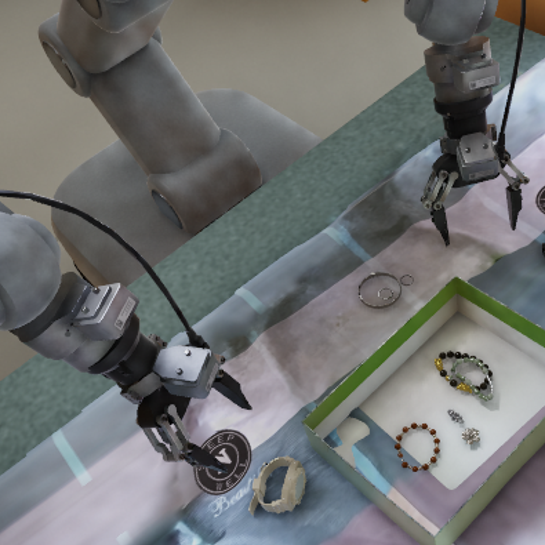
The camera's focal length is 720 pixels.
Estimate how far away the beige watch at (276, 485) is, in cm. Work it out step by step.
Real size ~ 6.5 cm
Opposite edges: (275, 458), (278, 513)
Apparent size = sqrt((278 - 275)**2 + (513 - 458)**2) = 55 px
Depth = focal length * real size / apparent size = 720 * 6.5 / 55 = 85.1 cm
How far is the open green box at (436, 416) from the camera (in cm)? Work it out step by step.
Real size ~ 28.5 cm
Opposite edges: (365, 495), (527, 318)
Apparent size = sqrt((527 - 365)**2 + (495 - 318)**2) = 240 px
Depth = focal length * real size / apparent size = 720 * 28.5 / 240 = 85.5 cm
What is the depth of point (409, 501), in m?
0.814
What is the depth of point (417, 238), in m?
1.022
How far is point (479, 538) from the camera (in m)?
0.773
